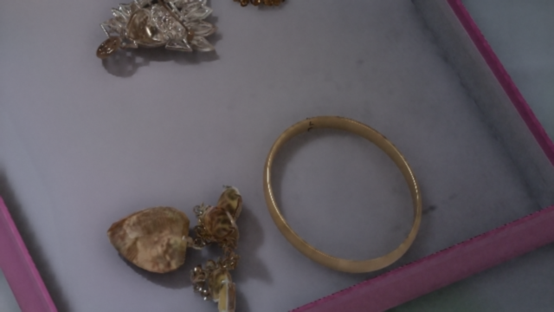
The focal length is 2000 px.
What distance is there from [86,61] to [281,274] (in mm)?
113

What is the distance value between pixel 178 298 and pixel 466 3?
0.18 meters

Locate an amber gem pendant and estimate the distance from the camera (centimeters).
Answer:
[153, 239], 69.9 centimeters

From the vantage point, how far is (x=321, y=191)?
0.73m

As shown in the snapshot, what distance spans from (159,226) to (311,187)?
0.06 metres

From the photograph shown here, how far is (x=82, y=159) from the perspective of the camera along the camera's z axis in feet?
2.38

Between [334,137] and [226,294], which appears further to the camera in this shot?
[334,137]

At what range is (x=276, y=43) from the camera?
764 millimetres

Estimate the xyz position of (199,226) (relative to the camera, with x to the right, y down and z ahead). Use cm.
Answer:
(-2.7, 2.5, 70.7)

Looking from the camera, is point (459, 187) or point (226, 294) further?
point (459, 187)

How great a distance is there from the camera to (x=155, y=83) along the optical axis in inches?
29.45

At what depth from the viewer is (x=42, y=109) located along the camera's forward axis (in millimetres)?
736

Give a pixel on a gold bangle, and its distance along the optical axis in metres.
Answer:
[353, 264], 0.710 metres

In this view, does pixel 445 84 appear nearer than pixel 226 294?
No

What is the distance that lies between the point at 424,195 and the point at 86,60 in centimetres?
13.6

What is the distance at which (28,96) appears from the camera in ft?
2.42

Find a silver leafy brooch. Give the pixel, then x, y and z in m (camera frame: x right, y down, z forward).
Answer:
[152,19], at (-0.047, -0.052, 0.756)

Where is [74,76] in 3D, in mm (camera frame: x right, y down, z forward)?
(-75, -30, 745)

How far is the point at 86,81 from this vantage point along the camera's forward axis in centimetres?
74.5

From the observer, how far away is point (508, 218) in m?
0.73
